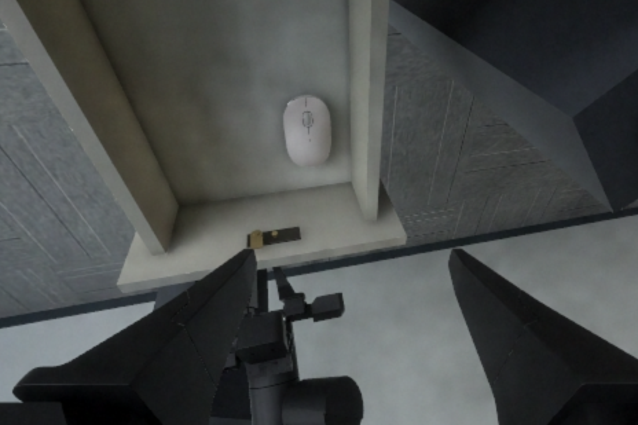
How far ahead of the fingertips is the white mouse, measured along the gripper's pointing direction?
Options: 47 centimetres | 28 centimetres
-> 28 centimetres
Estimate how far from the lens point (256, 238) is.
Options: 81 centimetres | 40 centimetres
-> 40 centimetres
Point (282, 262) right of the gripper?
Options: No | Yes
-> No
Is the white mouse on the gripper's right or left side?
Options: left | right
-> left
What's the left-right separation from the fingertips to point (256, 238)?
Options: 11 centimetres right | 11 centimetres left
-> 11 centimetres left
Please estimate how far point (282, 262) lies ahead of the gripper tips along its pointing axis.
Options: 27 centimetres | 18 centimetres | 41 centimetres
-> 18 centimetres
